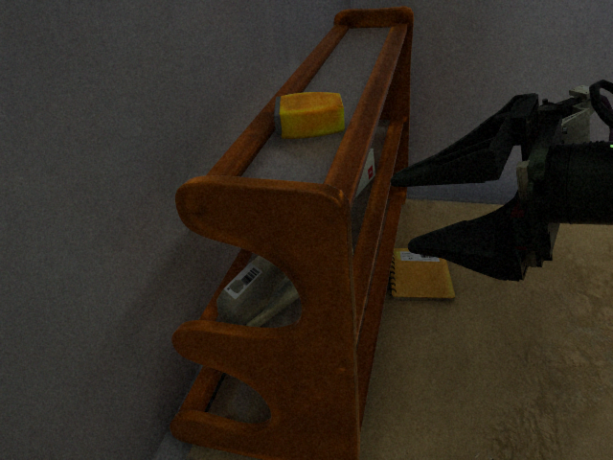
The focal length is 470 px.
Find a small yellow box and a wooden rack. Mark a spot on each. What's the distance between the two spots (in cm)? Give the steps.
Small yellow box: at (329, 111), depth ≈ 36.1 cm
Wooden rack: at (279, 386), depth ≈ 37.8 cm
Difference in the image plane ≈ 22.1 cm
Depth difference = 37.8 - 36.1 = 1.7 cm
Total distance = sqrt(difference in the image plane^2 + depth difference^2) = sqrt(22.1^2 + 1.7^2) = 22.2 cm
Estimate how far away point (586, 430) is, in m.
0.456
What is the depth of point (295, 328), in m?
0.332
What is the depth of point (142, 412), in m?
0.441
